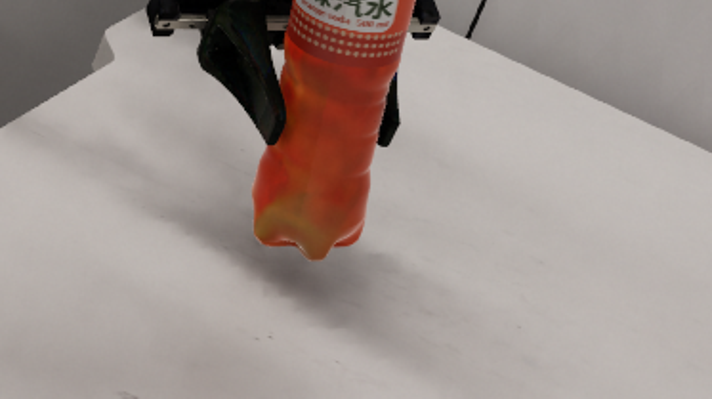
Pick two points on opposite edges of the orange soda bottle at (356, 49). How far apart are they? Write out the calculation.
Physical size ≈ 6.1 cm
Endpoints: (284, 33), (400, 60)
Size in pixels = √((400 − 284)² + (60 − 33)²) = 119 px
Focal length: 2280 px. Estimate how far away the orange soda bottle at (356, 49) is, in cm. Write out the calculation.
Depth = focal length × physical size ÷ size in pixels = 2280 × 6.1 ÷ 119 = 116.9 cm
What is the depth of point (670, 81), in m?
1.85
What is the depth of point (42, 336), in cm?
103.9
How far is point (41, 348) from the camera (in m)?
1.03
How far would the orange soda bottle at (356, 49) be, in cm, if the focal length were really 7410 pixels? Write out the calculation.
Depth = focal length × physical size ÷ size in pixels = 7410 × 6.1 ÷ 119 = 379.8 cm
